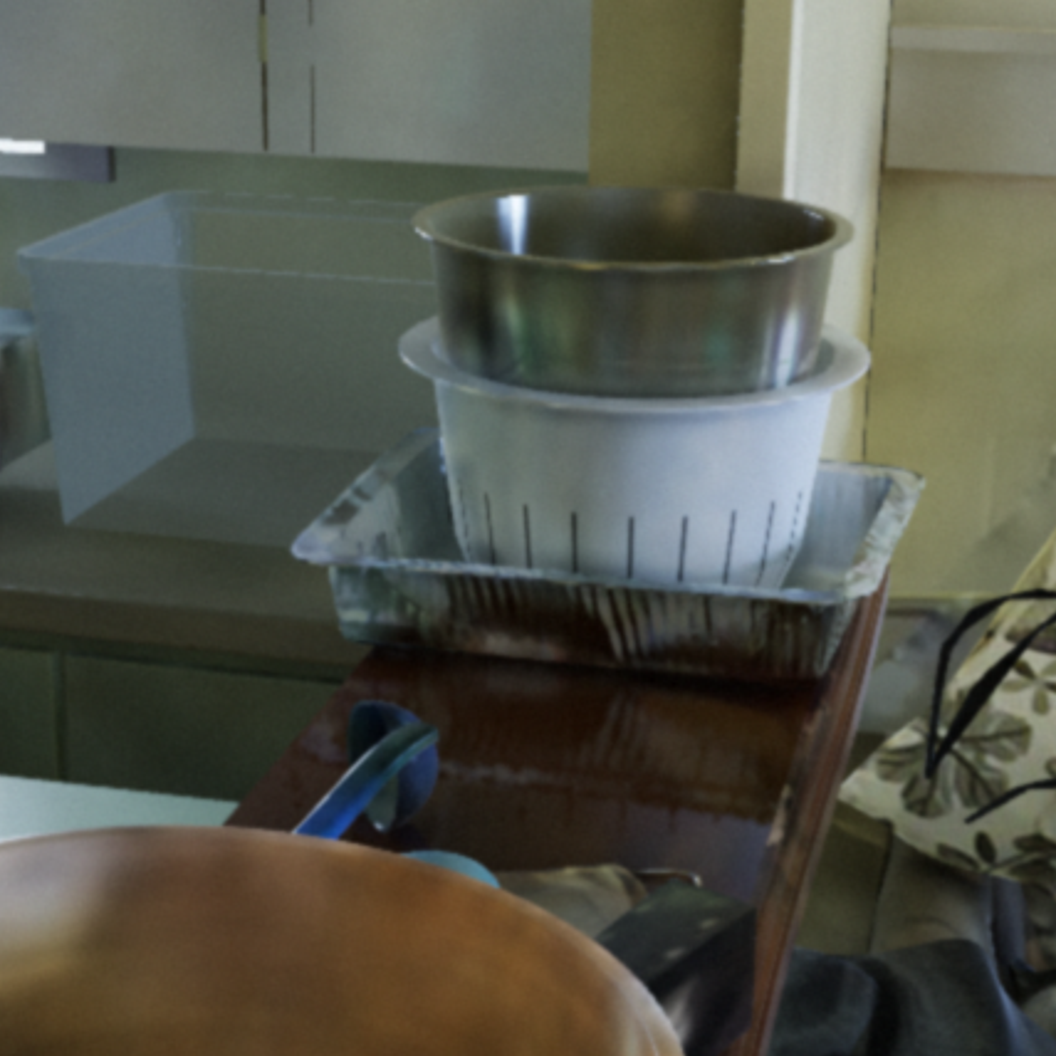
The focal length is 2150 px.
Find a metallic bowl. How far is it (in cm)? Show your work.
Pixel: (755, 327)
Edge pixels: (435, 291), (828, 291)
Apparent size = 828 - 435 = 393 px
Physical size ≈ 21.1 cm
Distance = focal length * physical size / apparent size = 2150 * 21.1 / 393 = 115.4 cm
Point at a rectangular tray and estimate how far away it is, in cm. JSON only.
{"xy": [394, 567], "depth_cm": 114.3}
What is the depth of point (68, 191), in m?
2.282
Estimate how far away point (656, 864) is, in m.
0.950
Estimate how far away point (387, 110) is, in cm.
178.0
